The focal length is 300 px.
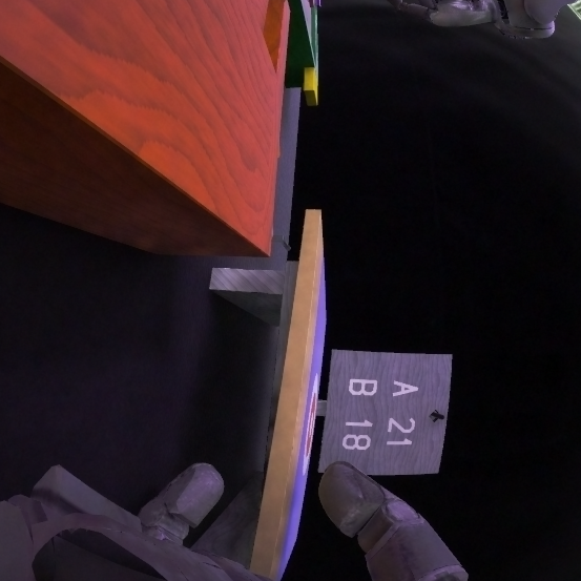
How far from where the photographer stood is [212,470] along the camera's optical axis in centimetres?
9.0

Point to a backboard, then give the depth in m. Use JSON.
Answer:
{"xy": [289, 426], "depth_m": 0.091}

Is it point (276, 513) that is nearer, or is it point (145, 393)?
point (276, 513)

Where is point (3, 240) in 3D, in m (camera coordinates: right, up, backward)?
(-0.061, 0.010, -0.044)

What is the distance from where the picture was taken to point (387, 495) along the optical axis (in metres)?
0.078

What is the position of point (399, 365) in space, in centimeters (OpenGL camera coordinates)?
(9.9, -6.8, -25.9)

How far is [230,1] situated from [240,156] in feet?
0.127

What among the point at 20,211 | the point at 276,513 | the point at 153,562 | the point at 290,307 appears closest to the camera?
the point at 153,562

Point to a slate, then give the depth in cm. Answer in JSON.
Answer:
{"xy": [378, 400], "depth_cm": 25.4}

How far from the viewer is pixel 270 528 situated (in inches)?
2.93

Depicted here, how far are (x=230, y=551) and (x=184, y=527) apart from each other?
0.307ft

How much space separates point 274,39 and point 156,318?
0.400ft

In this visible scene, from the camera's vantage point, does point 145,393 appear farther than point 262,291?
No

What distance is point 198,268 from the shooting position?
0.466 feet

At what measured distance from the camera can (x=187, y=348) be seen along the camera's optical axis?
135 millimetres

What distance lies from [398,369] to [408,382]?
0.052 ft

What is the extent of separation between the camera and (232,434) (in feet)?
0.668

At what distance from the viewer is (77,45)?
1.7 centimetres

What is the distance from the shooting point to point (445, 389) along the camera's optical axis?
0.249 meters
